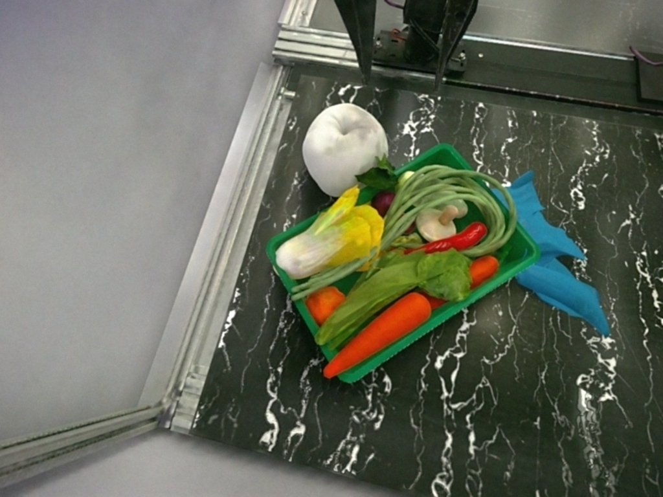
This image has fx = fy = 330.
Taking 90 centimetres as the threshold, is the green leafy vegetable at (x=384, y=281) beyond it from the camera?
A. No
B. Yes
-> A
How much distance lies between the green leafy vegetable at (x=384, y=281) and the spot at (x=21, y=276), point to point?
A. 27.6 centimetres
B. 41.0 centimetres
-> B
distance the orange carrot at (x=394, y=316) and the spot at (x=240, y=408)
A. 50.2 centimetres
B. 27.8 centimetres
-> B
